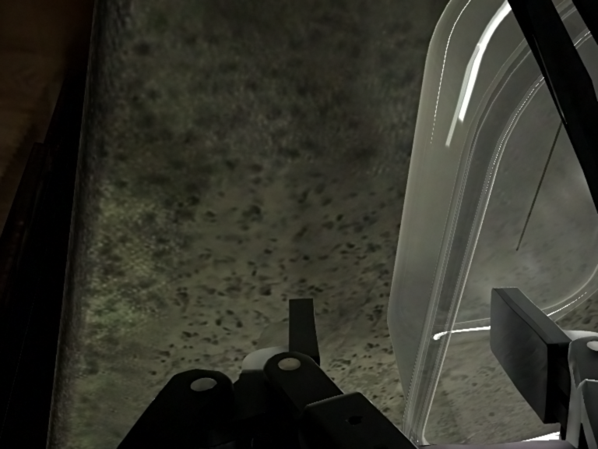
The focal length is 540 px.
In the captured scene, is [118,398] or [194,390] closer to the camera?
[194,390]

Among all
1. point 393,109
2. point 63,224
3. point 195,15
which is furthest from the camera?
point 63,224

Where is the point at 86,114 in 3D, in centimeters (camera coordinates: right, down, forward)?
(-6.3, -3.3, 16.1)

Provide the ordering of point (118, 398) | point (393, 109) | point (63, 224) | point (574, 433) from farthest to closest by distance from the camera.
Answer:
point (63, 224)
point (118, 398)
point (393, 109)
point (574, 433)

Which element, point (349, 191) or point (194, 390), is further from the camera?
point (349, 191)

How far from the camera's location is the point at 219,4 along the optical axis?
14.5 centimetres

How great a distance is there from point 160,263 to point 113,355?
57mm

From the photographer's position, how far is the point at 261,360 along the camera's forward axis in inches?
5.19

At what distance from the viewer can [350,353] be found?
0.850ft

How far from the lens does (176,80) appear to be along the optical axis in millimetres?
156

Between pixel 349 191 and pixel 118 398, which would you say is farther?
pixel 118 398

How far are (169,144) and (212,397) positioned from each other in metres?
0.09

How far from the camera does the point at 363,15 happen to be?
0.507ft

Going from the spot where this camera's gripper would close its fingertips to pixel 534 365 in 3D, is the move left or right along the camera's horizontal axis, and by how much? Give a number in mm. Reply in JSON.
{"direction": "right", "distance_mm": 28}

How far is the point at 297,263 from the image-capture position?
213 mm

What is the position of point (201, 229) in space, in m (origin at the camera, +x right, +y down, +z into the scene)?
(-0.035, 0.002, 0.193)

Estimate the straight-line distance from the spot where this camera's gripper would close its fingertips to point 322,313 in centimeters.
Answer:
7.1

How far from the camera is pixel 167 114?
16.3 centimetres

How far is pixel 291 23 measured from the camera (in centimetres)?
15.2

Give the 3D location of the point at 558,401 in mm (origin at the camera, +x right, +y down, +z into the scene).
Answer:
(61, 41, 127)

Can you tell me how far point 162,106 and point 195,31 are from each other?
25 mm

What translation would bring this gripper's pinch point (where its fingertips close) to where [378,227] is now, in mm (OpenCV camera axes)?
(-1, -28, 40)

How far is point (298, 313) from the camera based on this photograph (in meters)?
0.15

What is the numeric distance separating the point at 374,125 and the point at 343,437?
11.5cm

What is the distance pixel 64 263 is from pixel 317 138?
0.53 m

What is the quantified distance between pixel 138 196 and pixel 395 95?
9.0 cm

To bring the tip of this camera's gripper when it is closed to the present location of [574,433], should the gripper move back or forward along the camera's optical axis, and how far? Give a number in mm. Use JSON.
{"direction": "back", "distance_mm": 64}
